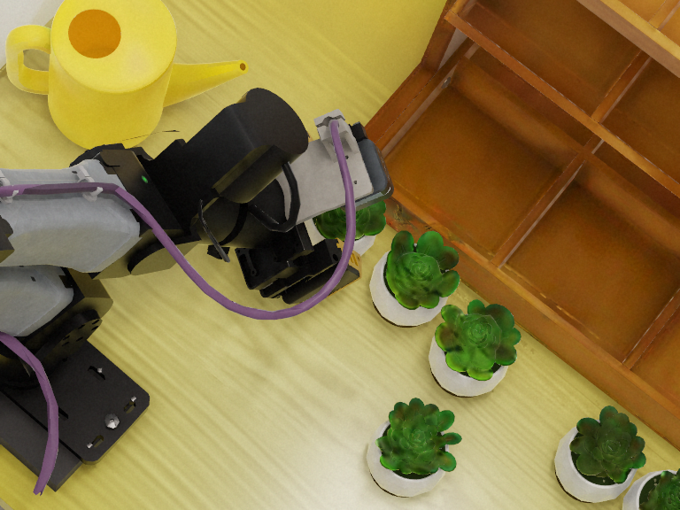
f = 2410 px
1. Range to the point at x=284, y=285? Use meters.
1.76 m.
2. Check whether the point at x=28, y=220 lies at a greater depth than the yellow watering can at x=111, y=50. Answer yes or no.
No.
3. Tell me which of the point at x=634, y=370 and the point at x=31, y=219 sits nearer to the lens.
The point at x=31, y=219.
